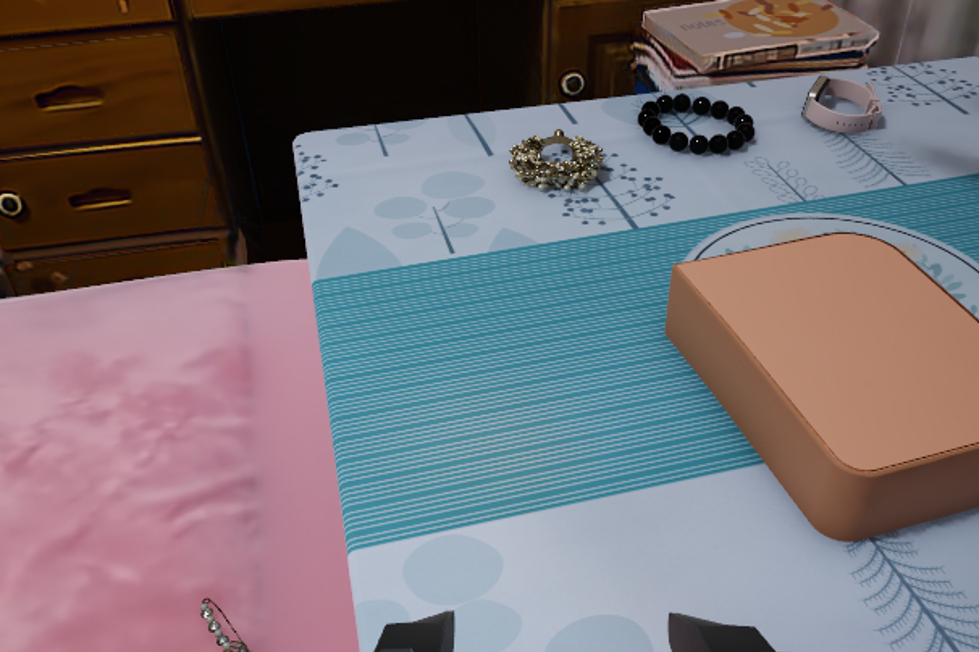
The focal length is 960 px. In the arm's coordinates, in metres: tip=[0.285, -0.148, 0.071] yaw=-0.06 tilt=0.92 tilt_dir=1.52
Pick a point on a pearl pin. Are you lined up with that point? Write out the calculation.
Pearl pin: pixel (212, 623)
Spot straight below the gripper: below the picture
Offset right in the picture: about -0.194 m
Offset up in the picture: about 0.202 m
Picture right, in the arm's axes = (cos(yaw), sin(yaw)) = (cos(-0.06), sin(-0.06)) = (0.998, -0.060)
Picture up, in the arm's axes = (-sin(yaw), cos(yaw)) = (0.060, 0.998)
Move = offset right * picture right + offset up * picture up = -0.194 * (0.998, -0.060) + 0.202 * (0.060, 0.998) = (-0.181, 0.213) m
New position = tip + move = (0.285, -0.148) + (-0.181, 0.213) = (0.104, 0.065) m
Length of the move = sqrt((-0.181)^2 + 0.213^2) = 0.280 m
Lined up (within 0.02 m)? 0.280 >= 0.02, so no
